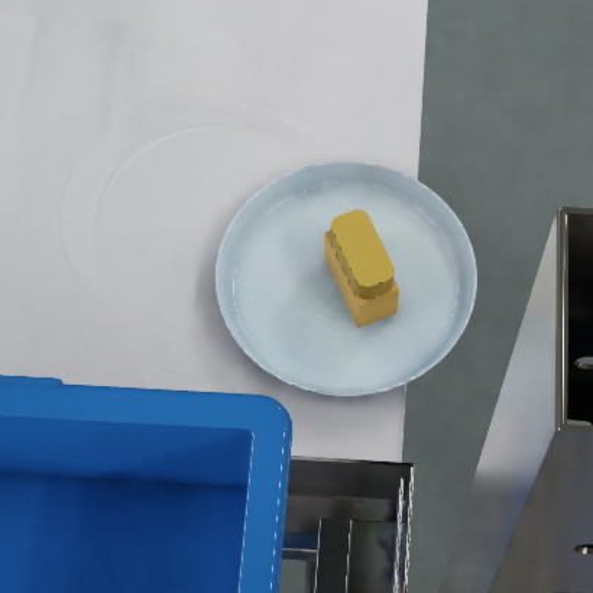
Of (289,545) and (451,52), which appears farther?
(451,52)

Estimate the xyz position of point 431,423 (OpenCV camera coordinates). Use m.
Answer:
(0.159, 0.149, 1.939)

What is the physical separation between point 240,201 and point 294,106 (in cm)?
9.1

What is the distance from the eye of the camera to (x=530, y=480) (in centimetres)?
39.2

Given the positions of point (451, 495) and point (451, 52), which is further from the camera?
point (451, 52)

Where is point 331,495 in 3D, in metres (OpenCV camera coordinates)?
(0.022, 0.121, 1.006)

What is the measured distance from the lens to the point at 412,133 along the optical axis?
1237 mm

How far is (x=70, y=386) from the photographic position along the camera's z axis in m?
0.831

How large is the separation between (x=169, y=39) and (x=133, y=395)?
1.668ft

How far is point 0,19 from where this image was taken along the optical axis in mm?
1281

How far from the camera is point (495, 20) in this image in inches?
85.30

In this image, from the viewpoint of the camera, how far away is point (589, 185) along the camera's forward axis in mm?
2066

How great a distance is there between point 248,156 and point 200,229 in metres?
0.069

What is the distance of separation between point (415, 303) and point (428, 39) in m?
1.045

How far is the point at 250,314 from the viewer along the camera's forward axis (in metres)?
1.168

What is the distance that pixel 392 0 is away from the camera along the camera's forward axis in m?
1.288

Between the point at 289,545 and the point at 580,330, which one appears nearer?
the point at 580,330
